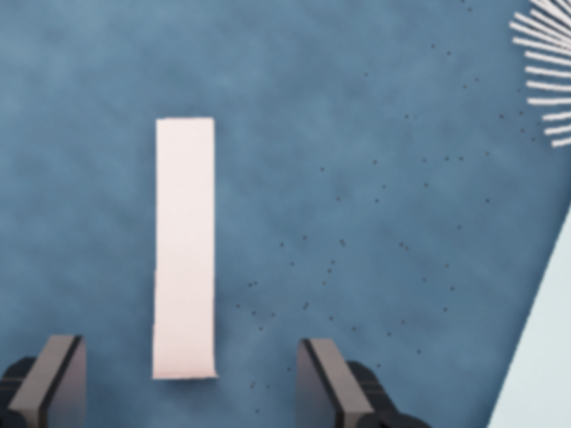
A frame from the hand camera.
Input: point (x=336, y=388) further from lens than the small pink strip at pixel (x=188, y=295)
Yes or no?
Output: no
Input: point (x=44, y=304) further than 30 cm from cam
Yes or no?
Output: no
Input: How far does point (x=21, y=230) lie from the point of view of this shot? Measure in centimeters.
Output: It's 17.4 cm away.
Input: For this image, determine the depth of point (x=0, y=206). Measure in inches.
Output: Close to 6.8 in.
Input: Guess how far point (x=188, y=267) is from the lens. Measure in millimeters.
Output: I'd say 179 mm.
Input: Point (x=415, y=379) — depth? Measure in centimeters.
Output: Estimated at 18.8 cm.
